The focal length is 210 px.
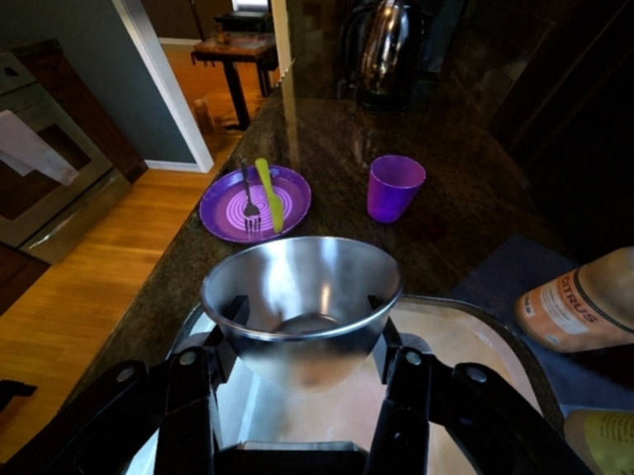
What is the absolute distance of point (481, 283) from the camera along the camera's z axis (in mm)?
284

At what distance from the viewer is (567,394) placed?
0.211 metres

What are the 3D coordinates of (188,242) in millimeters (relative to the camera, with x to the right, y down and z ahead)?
(-203, 8, 329)

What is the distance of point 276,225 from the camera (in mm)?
340

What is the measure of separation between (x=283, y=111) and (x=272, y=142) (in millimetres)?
168

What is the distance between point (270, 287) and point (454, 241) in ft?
1.019

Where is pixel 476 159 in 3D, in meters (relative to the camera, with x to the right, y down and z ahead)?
(0.349, -0.171, 0.455)

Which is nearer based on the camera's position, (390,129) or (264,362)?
(264,362)

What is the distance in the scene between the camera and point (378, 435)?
2.03 inches

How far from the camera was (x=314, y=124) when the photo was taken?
1.829 feet

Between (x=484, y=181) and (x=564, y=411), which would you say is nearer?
(x=564, y=411)

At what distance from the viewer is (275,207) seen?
1.166 feet

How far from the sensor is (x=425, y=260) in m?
0.306

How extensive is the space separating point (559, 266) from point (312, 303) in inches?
14.99

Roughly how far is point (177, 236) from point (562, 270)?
578mm

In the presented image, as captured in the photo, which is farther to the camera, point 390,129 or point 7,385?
point 7,385

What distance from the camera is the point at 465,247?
318mm
